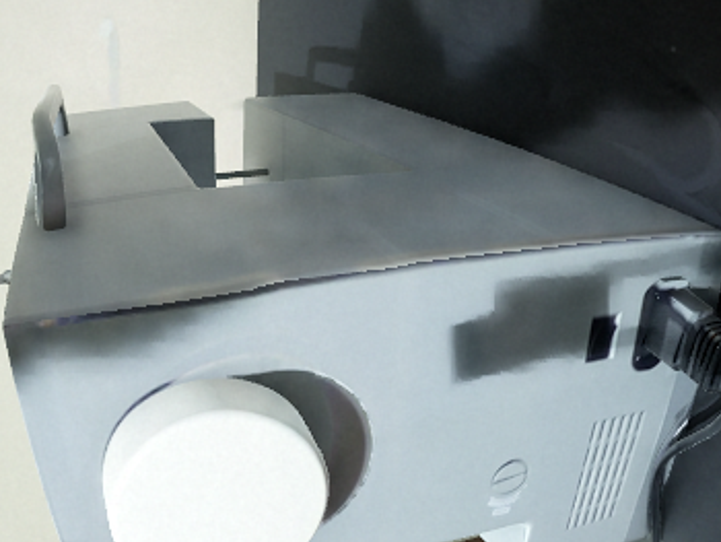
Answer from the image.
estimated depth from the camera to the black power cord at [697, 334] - 25.4 cm
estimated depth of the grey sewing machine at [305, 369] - 22.5 cm
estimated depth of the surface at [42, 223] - 26.8 cm
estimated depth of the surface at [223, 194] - 30.0 cm
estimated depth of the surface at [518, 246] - 24.7 cm
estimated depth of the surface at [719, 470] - 29.4 cm
